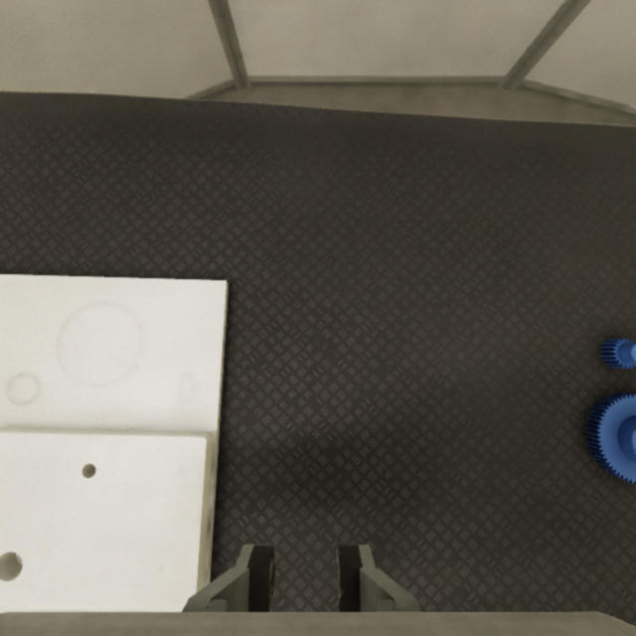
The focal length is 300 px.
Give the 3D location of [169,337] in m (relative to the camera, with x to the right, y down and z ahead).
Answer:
(-0.111, 0.014, 0.221)

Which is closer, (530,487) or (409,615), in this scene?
(409,615)

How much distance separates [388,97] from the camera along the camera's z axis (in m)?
1.082

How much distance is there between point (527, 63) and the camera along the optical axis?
3.227 ft

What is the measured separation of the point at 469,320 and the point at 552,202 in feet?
0.406

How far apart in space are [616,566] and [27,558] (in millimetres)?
401

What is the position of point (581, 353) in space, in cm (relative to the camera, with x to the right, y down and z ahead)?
(20.5, 2.7, 23.1)

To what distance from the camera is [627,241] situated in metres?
0.242

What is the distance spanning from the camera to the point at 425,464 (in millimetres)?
219

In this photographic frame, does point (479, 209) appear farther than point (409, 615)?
Yes

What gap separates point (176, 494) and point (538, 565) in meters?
0.258

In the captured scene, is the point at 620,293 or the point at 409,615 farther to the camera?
the point at 620,293

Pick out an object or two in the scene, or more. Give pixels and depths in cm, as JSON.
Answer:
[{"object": "small blue gear", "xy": [623, 354], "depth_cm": 21.5}]

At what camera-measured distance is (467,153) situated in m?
0.250

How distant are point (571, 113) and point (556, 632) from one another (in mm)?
1564

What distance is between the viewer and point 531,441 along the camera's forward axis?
8.75 inches

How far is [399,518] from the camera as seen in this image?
0.214 metres

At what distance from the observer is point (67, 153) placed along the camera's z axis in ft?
0.803
